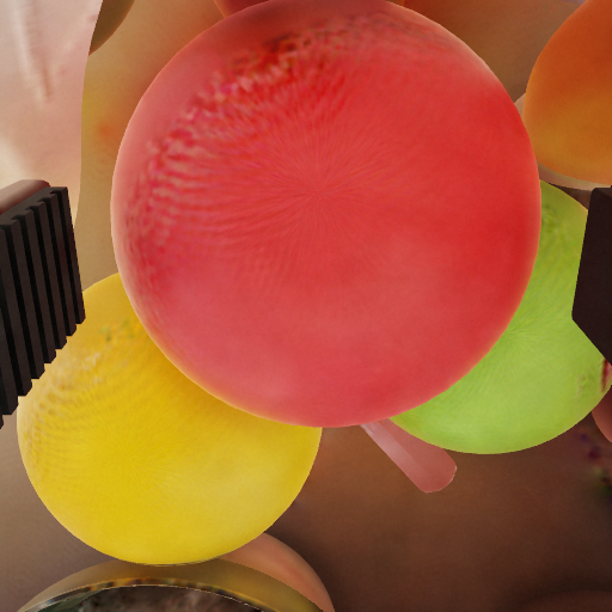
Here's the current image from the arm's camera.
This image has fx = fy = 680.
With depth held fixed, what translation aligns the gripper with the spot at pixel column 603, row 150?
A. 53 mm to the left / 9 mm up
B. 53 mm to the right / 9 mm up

B

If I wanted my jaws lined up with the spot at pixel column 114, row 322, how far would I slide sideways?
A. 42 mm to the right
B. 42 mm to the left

B

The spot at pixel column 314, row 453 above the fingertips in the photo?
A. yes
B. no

B

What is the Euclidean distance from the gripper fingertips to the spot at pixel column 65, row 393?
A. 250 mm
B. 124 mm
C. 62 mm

C

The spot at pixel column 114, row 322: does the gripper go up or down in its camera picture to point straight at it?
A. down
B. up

A

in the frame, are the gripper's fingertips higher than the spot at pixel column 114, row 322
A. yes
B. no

A

